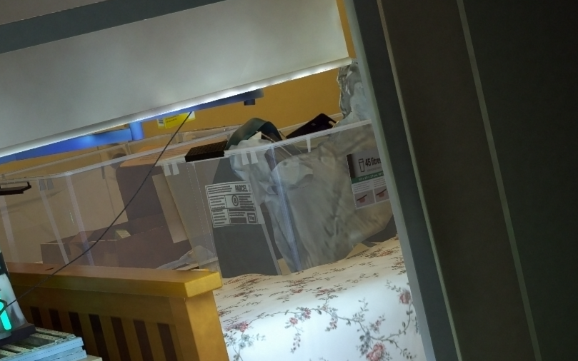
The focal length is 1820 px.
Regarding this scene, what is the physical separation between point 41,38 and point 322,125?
1.374 metres

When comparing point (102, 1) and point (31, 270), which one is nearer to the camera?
point (102, 1)

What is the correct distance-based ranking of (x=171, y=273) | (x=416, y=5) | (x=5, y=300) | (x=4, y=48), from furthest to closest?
(x=5, y=300) → (x=171, y=273) → (x=416, y=5) → (x=4, y=48)

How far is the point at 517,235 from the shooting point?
282.2 cm

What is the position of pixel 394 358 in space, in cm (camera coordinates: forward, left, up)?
(308.1, -17.8, -30.3)

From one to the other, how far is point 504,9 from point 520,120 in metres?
0.174

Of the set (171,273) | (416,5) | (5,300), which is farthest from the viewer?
(5,300)

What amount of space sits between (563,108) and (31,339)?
106.6cm

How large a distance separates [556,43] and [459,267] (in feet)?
1.276

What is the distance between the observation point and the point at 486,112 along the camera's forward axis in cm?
280.0

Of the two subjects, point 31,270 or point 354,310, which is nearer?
point 354,310

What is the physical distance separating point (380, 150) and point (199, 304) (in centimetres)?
38.5

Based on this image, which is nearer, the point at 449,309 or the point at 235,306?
the point at 449,309

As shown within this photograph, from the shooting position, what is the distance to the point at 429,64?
9.094 ft

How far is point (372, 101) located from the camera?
2756mm

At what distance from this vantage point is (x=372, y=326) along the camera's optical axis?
3063mm

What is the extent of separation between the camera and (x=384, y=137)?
275.5cm

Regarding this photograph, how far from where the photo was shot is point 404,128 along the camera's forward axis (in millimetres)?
2768

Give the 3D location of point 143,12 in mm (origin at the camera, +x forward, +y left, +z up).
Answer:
(2583, 206, 239)

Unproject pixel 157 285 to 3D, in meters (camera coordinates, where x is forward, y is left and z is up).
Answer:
(2.922, 0.212, -0.168)

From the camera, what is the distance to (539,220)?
2.840 meters

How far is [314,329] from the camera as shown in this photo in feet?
9.896

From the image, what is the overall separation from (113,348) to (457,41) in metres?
0.865
